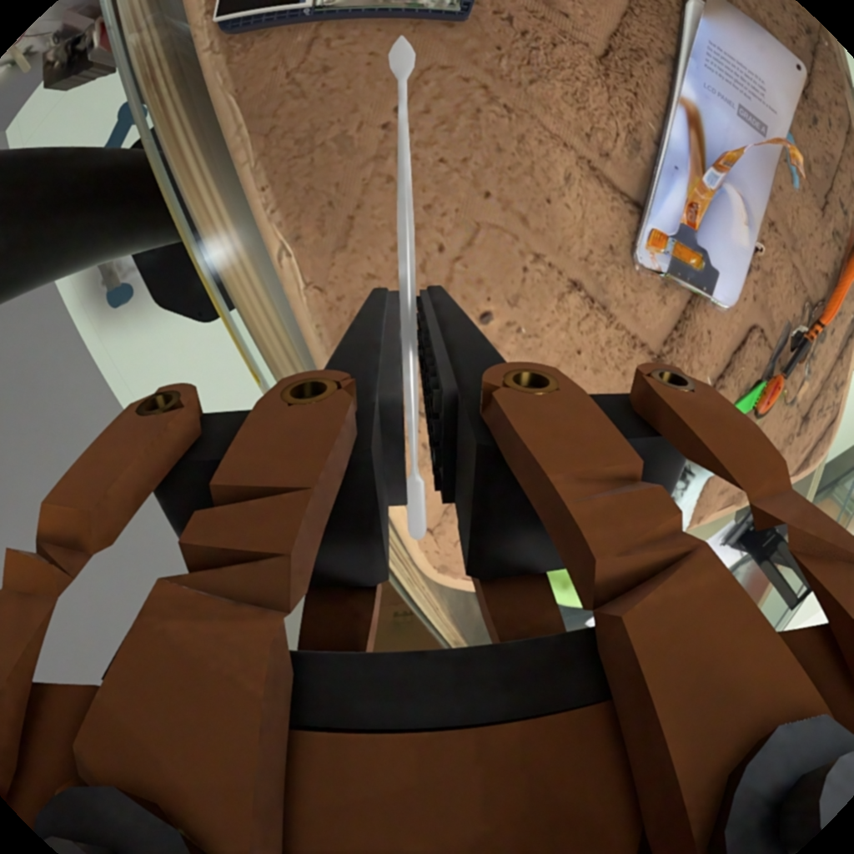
Prompt: In this image, how far are the gripper's fingertips from the orange flex cable located at column 725, row 162?
A) 55.0 centimetres B) 16.6 centimetres C) 30.2 centimetres D) 100.1 centimetres
Response: B

Prompt: From the jaws, how far left or right is the dark blue phone chassis located at column 281, row 18?
A) 5.2 centimetres to the left B) 5.2 centimetres to the right
Response: A

Prompt: how far do I still have to push forward to be even with the dark blue phone chassis located at column 281, row 18
A) 6.7 centimetres B) 12.1 centimetres C) 3.7 centimetres D) 2.0 centimetres
Response: A

